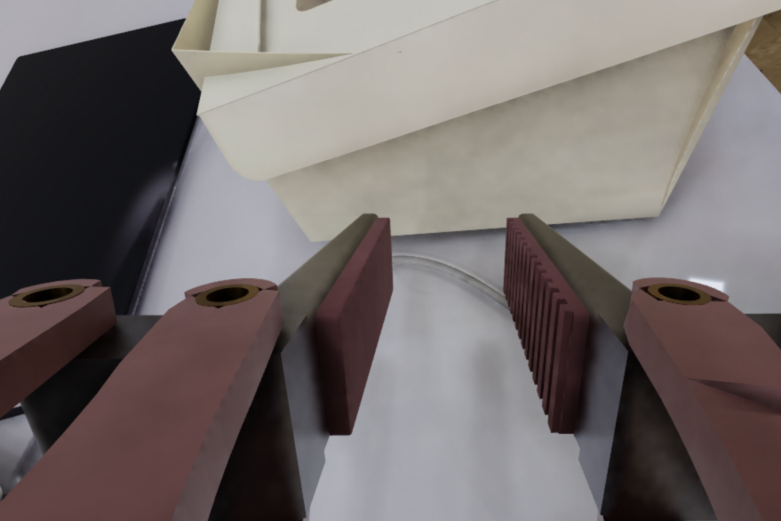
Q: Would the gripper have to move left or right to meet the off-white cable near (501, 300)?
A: From what I can see, right.
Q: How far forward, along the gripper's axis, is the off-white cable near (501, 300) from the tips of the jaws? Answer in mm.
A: Roughly 36 millimeters.
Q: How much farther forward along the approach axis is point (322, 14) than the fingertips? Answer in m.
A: Point (322, 14) is 0.011 meters ahead.
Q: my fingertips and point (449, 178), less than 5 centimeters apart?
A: Yes
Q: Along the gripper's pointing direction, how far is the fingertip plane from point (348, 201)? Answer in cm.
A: Roughly 3.9 centimeters.
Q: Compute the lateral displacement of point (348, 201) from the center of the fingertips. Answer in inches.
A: Estimate: 1.3 inches to the left.
